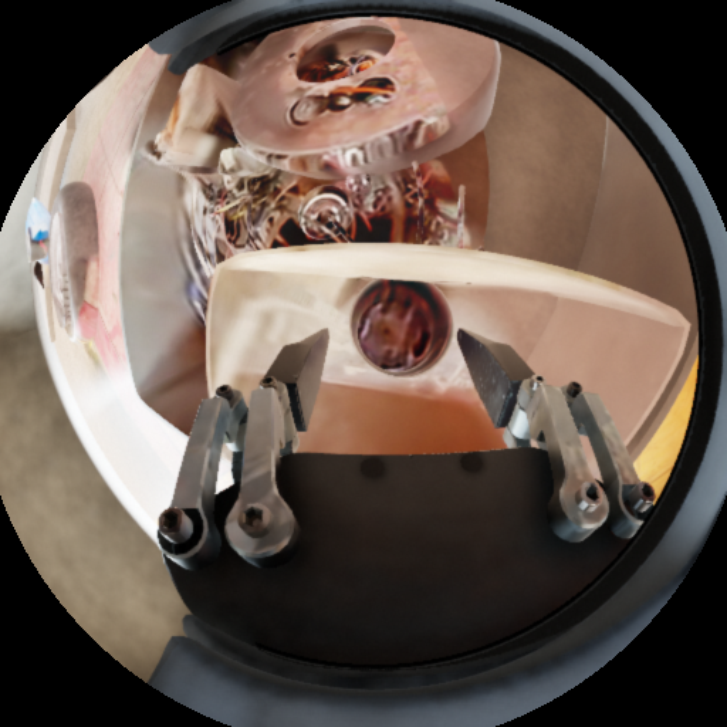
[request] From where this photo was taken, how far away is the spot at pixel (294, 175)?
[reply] About 12.7 cm.
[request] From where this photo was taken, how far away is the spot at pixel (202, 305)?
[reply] About 18.1 cm.
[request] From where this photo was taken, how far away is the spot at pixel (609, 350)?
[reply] About 7.2 cm.
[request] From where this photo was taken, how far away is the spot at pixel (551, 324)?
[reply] About 13.3 cm.
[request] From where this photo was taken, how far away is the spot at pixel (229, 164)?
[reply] About 11.3 cm.
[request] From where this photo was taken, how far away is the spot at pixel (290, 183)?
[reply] About 12.9 cm.
